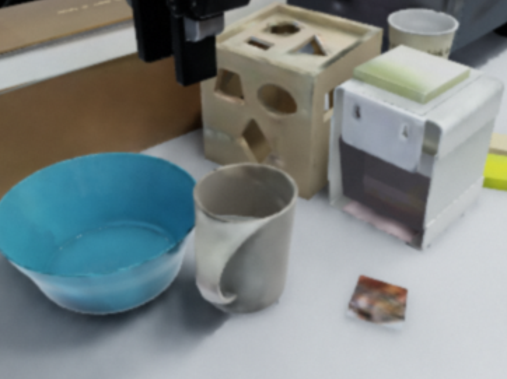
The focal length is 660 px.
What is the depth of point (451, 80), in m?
0.584
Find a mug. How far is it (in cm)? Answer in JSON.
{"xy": [241, 235], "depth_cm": 48.1}
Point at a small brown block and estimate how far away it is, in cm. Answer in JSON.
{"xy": [384, 311], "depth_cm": 53.9}
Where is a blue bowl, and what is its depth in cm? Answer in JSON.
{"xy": [107, 227], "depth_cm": 63.9}
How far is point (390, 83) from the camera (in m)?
0.577
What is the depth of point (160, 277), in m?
0.541
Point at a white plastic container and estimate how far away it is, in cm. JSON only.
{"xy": [377, 186], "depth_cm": 63.9}
